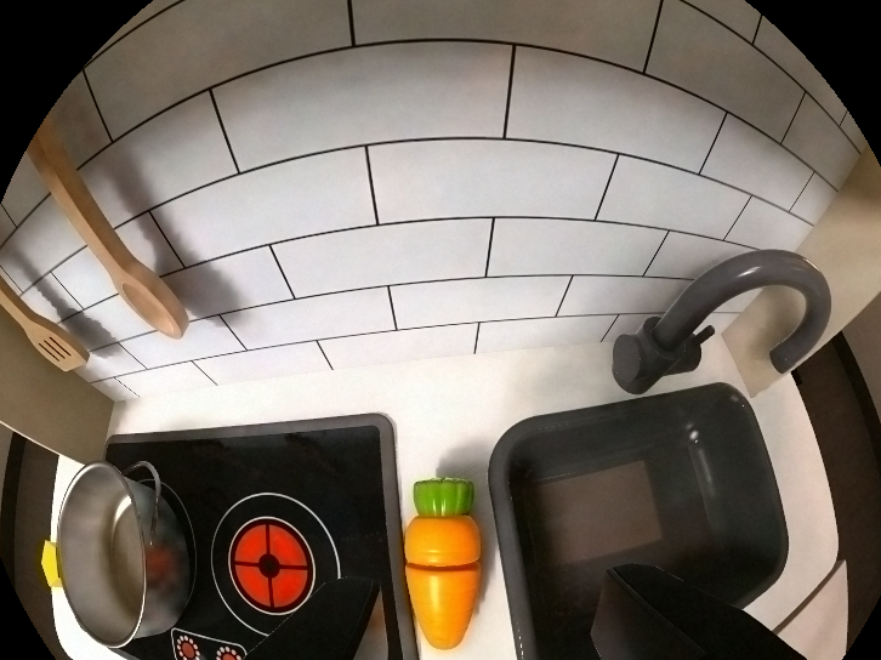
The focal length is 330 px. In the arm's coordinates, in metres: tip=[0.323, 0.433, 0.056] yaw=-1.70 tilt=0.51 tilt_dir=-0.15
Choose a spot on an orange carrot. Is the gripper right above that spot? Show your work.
Orange carrot: pixel (452, 586)
Spot straight below the gripper: (470, 578)
Offset right in the image ~ -0.009 m
Offset up in the image ~ -0.003 m
Image right, in the arm's axes = (cos(yaw), sin(yaw)) = (cos(-1.70), sin(-1.70)) = (-0.129, -0.992)
Image up, in the arm's axes = (-sin(yaw), cos(yaw)) = (0.992, -0.129)
Move = offset right * image right + offset up * image up = -0.009 * (-0.129, -0.992) + (-0.003) * (0.992, -0.129) = (-0.002, 0.009) m
Goal = tip + move = (0.323, 0.433) + (-0.002, 0.009) = (0.321, 0.442) m
Length of the move = sqrt((-0.002)**2 + 0.009**2) = 0.009 m
Lined up (within 0.02 m)? 0.009 < 0.02, so yes
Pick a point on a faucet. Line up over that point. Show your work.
Faucet: pixel (687, 305)
Spot straight below the gripper: (470, 578)
Offset right in the image ~ 0.118 m
Offset up in the image ~ 0.120 m
Image right, in the arm's axes = (cos(yaw), sin(yaw)) = (cos(-1.70), sin(-1.70)) = (-0.129, -0.992)
Image up, in the arm's axes = (-sin(yaw), cos(yaw)) = (0.992, -0.129)
Move = offset right * image right + offset up * image up = 0.118 * (-0.129, -0.992) + 0.120 * (0.992, -0.129) = (0.104, -0.133) m
Goal = tip + move = (0.323, 0.433) + (0.104, -0.133) = (0.427, 0.300) m
Length of the move = sqrt(0.104**2 + (-0.133)**2) = 0.169 m
Already lined up (within 0.02 m)? 0.169 >= 0.02, so no
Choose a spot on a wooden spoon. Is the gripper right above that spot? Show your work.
Wooden spoon: pixel (114, 252)
Spot straight below the gripper: (470, 578)
Offset right in the image ~ -0.140 m
Offset up in the image ~ 0.097 m
Image right, in the arm's axes = (cos(yaw), sin(yaw)) = (cos(-1.70), sin(-1.70)) = (-0.129, -0.992)
Image up, in the arm's axes = (-sin(yaw), cos(yaw)) = (0.992, -0.129)
Move = offset right * image right + offset up * image up = -0.140 * (-0.129, -0.992) + 0.097 * (0.992, -0.129) = (0.114, 0.126) m
Goal = tip + move = (0.323, 0.433) + (0.114, 0.126) = (0.437, 0.559) m
Length of the move = sqrt(0.114**2 + 0.126**2) = 0.170 m
Lined up (within 0.02 m)? 0.170 >= 0.02, so no
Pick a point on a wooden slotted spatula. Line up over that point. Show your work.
Wooden slotted spatula: pixel (74, 350)
Spot straight below the gripper: (470, 578)
Offset right in the image ~ -0.240 m
Offset up in the image ~ 0.086 m
Image right, in the arm's axes = (cos(yaw), sin(yaw)) = (cos(-1.70), sin(-1.70)) = (-0.129, -0.992)
Image up, in the arm's axes = (-sin(yaw), cos(yaw)) = (0.992, -0.129)
Move = offset right * image right + offset up * image up = -0.240 * (-0.129, -0.992) + 0.086 * (0.992, -0.129) = (0.116, 0.227) m
Goal = tip + move = (0.323, 0.433) + (0.116, 0.227) = (0.439, 0.660) m
Length of the move = sqrt(0.116**2 + 0.227**2) = 0.255 m
Already lined up (within 0.02 m)? 0.255 >= 0.02, so no
